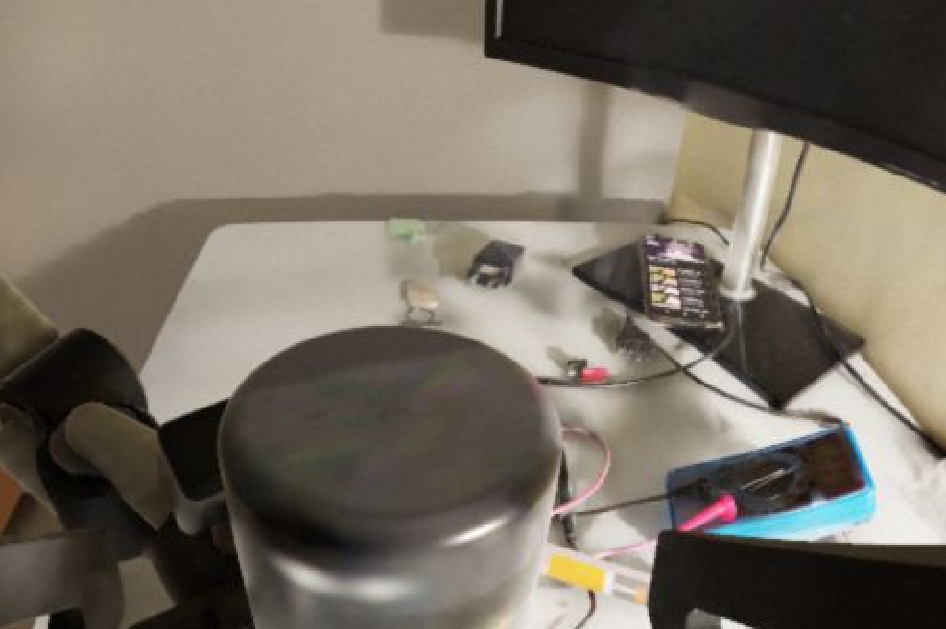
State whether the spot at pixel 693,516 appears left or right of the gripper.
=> right
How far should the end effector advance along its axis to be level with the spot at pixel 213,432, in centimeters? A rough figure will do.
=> 7
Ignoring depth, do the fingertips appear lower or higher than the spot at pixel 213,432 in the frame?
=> Lower
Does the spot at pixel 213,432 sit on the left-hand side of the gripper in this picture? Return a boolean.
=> True
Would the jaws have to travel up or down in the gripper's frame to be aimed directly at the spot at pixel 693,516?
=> down
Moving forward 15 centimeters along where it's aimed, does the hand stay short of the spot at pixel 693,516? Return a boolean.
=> True
